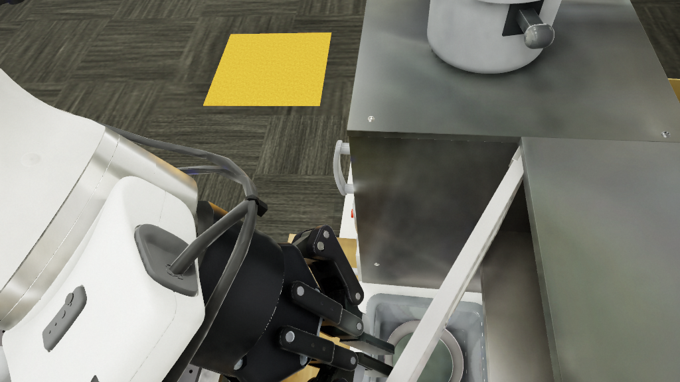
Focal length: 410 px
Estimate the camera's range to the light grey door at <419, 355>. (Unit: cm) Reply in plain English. The light grey door at <419, 355> sits 26.7 centimeters from the camera.
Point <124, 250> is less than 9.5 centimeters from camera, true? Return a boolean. False
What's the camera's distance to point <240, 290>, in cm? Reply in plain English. The range from the camera to point <240, 290> is 18.7 centimeters.
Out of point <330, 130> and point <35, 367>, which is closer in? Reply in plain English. Of point <330, 130> and point <35, 367>, the one in front from the camera's view is point <35, 367>.
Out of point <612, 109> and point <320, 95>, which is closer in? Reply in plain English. In this photo, of point <612, 109> and point <320, 95>, the one closer to the camera is point <612, 109>.
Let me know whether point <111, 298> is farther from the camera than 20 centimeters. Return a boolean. False
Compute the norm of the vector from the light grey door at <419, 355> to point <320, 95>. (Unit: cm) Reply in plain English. The straight-line distance between the light grey door at <419, 355> and point <320, 95> is 193.6 centimeters.
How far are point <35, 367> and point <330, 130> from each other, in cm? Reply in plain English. Straight-line distance, point <35, 367> to point <330, 130>: 186.2 centimeters.
